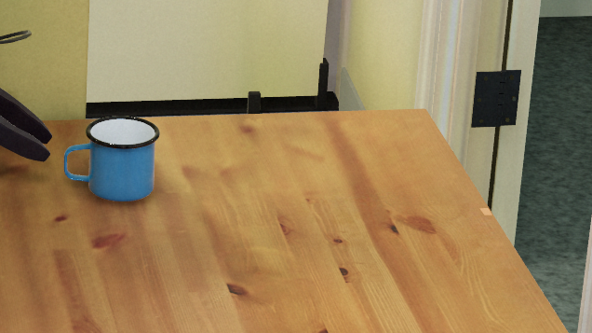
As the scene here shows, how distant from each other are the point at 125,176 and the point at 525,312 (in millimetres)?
527

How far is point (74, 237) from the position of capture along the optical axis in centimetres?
279.7

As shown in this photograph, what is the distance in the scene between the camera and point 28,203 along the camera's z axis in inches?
113.03

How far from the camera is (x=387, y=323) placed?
104.31 inches

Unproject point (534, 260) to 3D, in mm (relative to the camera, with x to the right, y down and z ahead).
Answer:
(452, 178, 4453)

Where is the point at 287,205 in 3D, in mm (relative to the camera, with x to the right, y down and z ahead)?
(-11, 48, 2909)

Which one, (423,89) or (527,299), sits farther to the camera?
(423,89)

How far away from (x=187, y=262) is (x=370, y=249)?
22.4cm

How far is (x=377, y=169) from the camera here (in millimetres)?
3021

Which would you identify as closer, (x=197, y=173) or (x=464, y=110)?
(x=197, y=173)

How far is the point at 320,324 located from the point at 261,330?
0.070 meters

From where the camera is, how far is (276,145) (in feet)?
10.066

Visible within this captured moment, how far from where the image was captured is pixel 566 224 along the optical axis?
460.4 cm

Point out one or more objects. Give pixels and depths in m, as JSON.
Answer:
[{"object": "mug", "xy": [121, 163], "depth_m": 2.863}]

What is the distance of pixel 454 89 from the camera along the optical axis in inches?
166.08

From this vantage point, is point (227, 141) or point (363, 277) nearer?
point (363, 277)

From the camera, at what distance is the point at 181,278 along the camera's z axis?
2.718m

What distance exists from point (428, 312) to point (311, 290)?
139mm
